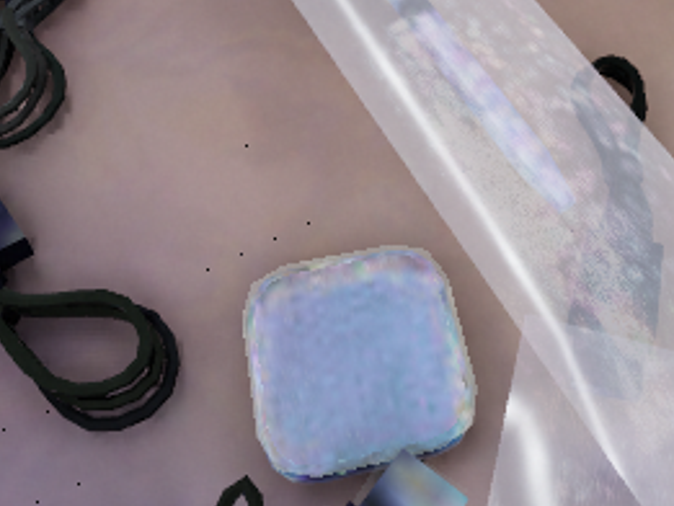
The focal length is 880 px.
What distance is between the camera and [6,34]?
0.673 ft

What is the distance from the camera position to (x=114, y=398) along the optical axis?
169 mm

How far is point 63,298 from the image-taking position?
173mm

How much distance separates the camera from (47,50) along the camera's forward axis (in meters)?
0.205
